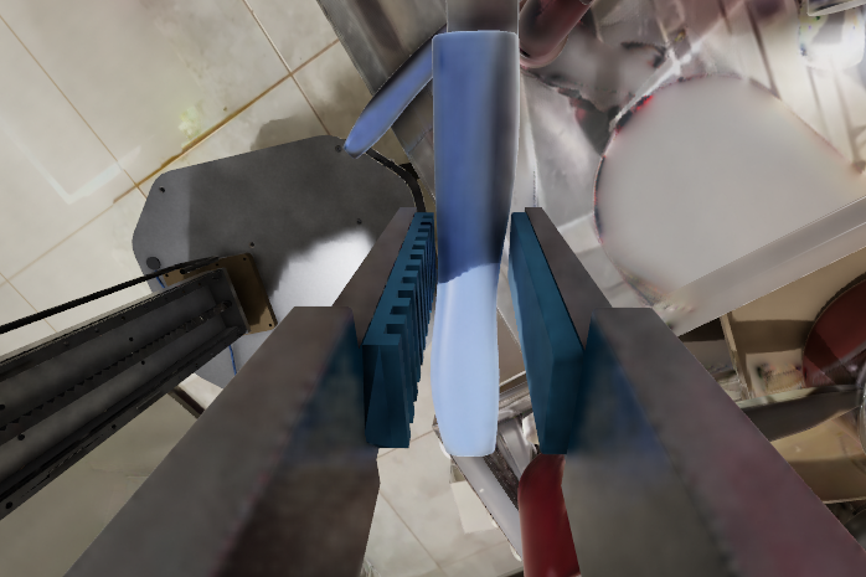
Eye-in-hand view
(1) how much the gripper must go left-right, up-down and front-back for touching the saucepan near (833, 346), in m? A rough figure will do.
Solution: 0.30 meters right, 0.16 meters down, 0.18 meters forward
